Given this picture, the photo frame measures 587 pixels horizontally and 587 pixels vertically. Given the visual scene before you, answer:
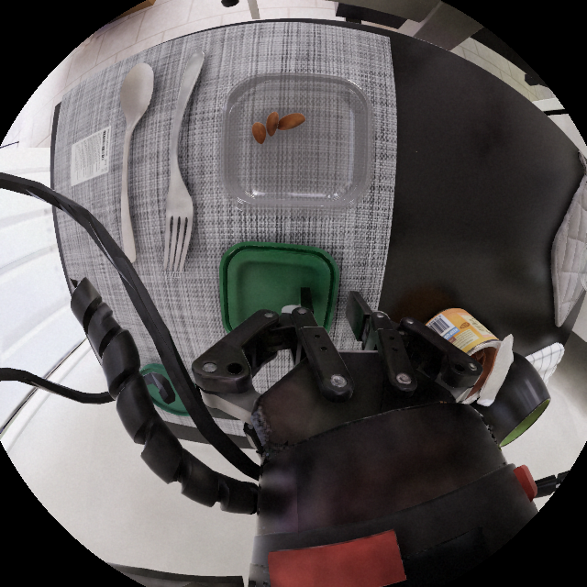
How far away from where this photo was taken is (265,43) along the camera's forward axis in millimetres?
92

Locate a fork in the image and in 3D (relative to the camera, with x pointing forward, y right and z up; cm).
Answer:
(175, 198), at (14.1, -8.7, 7.0)

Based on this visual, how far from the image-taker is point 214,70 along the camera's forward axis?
0.102 m

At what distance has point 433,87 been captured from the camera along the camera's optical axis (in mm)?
103

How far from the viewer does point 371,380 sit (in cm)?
8.1

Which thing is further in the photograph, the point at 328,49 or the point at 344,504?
the point at 328,49

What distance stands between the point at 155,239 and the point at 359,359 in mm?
171

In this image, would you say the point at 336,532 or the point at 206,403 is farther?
the point at 206,403

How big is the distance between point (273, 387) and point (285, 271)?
102 millimetres

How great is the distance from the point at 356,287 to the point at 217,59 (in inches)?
8.54

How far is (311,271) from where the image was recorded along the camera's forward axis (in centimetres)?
16.6

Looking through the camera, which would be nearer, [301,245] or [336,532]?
[336,532]

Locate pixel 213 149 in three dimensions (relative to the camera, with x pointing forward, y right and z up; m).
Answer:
(0.131, -0.057, 0.102)

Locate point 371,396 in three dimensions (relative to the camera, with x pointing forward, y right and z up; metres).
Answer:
(0.073, 0.029, -0.038)

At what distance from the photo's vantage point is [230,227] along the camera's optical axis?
15.5 cm

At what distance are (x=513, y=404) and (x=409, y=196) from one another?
0.239 metres

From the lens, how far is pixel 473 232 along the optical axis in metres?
0.154

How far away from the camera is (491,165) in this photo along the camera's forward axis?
0.414 feet

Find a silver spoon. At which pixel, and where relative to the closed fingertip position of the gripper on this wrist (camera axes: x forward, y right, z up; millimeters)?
(137, 96), offset (-72, -153, 164)

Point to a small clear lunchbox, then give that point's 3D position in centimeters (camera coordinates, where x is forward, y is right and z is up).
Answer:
(309, 171), at (13.7, 1.1, 8.3)
